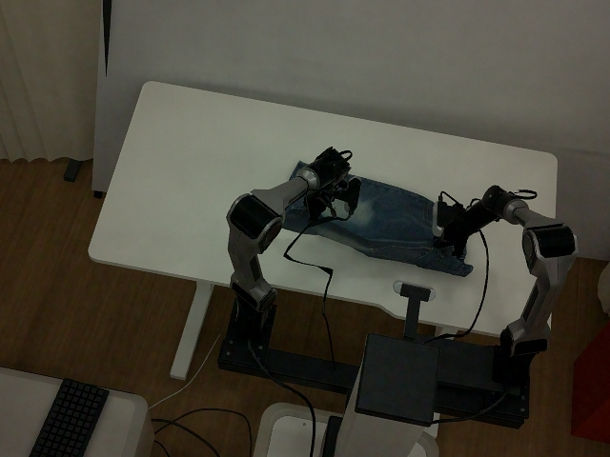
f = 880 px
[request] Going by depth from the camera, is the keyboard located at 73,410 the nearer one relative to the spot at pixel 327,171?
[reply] nope
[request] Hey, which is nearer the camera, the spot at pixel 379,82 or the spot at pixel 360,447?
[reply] the spot at pixel 360,447
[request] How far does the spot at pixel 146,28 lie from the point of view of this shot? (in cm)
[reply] 241 centimetres
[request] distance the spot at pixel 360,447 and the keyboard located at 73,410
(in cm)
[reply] 106 centimetres
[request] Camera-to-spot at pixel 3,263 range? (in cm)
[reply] 305 centimetres
